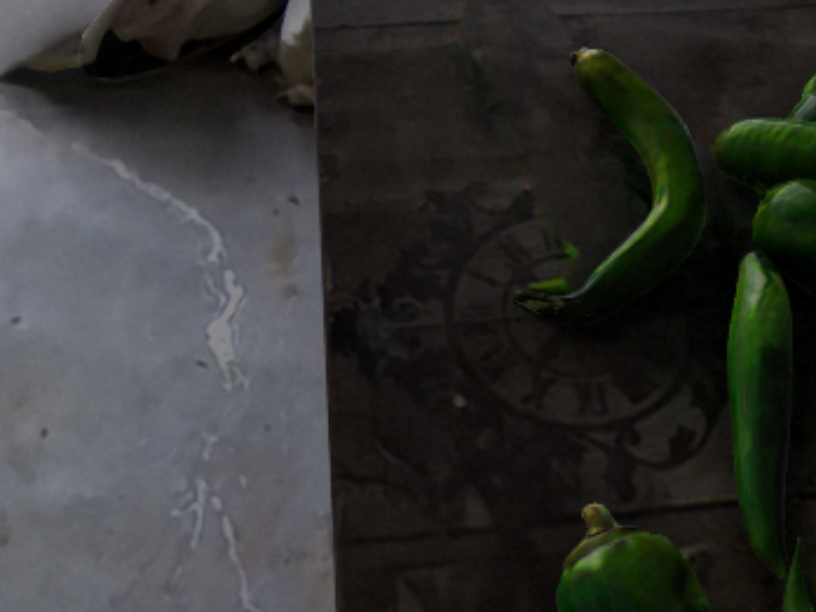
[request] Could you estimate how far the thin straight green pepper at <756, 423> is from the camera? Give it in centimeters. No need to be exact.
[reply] The camera is 26 centimetres from the thin straight green pepper at <756, 423>.
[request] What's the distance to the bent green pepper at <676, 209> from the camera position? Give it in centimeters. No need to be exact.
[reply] 30 centimetres or so.
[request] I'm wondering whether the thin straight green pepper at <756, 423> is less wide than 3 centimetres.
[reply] Yes
